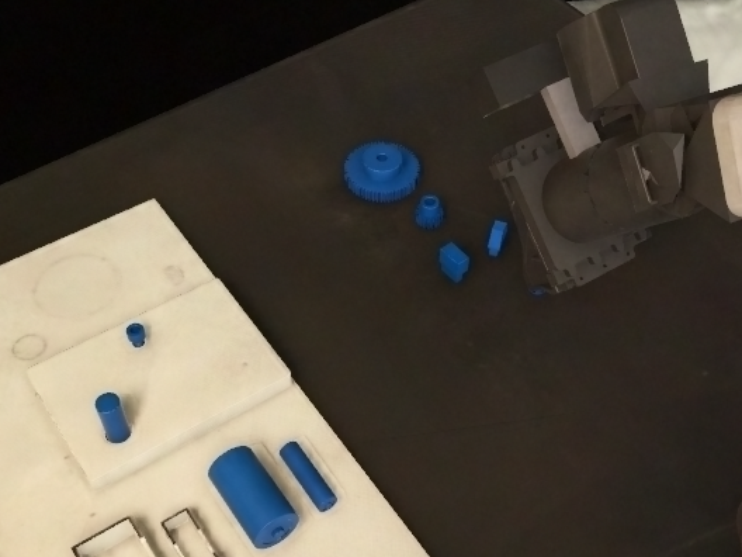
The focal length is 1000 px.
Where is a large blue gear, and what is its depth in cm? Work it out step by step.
Position in the image: (401, 173)
Edge pixels: (344, 171), (420, 171)
Size in the image = 420 − 344 = 76 px
Real size ≈ 6.2 cm
Distance from the camera = focal length × real size ÷ size in the image = 1000 × 6.2 ÷ 76 = 81.6 cm
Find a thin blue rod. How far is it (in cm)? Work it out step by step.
Position in the image: (300, 473)
Edge pixels: (285, 444), (330, 507)
Size in the image = √((330 − 285)² + (507 − 444)²) = 77 px
Real size ≈ 5.2 cm
Distance from the camera = focal length × real size ÷ size in the image = 1000 × 5.2 ÷ 77 = 67.5 cm
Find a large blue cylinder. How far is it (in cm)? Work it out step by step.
Position in the image: (243, 480)
Edge pixels: (224, 452), (282, 539)
Size in the image = √((282 − 224)² + (539 − 452)²) = 105 px
Real size ≈ 6.6 cm
Distance from the camera = focal length × real size ÷ size in the image = 1000 × 6.6 ÷ 105 = 62.9 cm
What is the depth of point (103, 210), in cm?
80.9
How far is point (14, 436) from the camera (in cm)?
67.2
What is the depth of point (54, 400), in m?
0.675
